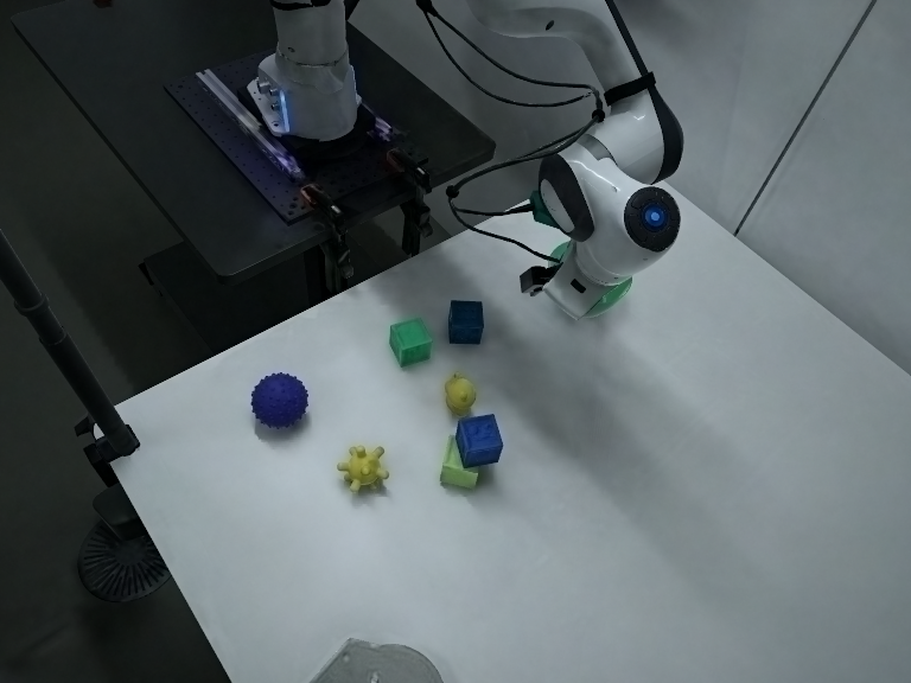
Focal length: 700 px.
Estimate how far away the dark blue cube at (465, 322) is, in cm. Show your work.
True size ≈ 7.3 cm
Edges: (465, 343), (467, 301)
Size in pixels = √((467 - 465)² + (343 - 301)²) = 42 px
Distance from the camera = focal length × true size / size in pixels = 700 × 7.3 / 42 = 121.7 cm
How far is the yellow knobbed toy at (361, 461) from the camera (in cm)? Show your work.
True size ≈ 5.8 cm
Edges: (359, 446), (364, 484)
Size in pixels = √((364 - 359)² + (484 - 446)²) = 38 px
Distance from the camera = focal length × true size / size in pixels = 700 × 5.8 / 38 = 106.8 cm
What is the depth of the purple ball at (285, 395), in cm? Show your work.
True size ≈ 8.3 cm
Edges: (256, 417), (302, 384)
Size in pixels = √((302 - 256)² + (417 - 384)²) = 57 px
Distance from the camera = focal length × true size / size in pixels = 700 × 8.3 / 57 = 101.9 cm
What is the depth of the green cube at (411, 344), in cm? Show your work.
True size ≈ 7.4 cm
Edges: (404, 321), (417, 362)
Size in pixels = √((417 - 404)² + (362 - 321)²) = 43 px
Distance from the camera = focal length × true size / size in pixels = 700 × 7.4 / 43 = 120.5 cm
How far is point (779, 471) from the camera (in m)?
1.133
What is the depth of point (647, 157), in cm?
80.8
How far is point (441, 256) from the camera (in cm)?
133.3
